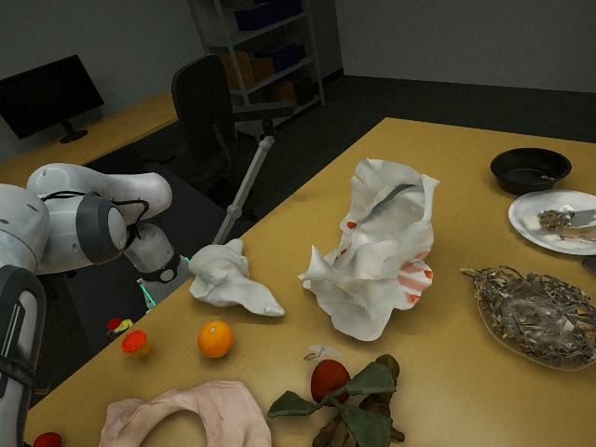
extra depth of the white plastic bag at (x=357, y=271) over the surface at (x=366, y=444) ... 30.7 cm
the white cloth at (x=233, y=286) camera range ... 79.2 cm
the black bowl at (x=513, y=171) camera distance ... 99.6 cm
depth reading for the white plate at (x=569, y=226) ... 78.7 cm
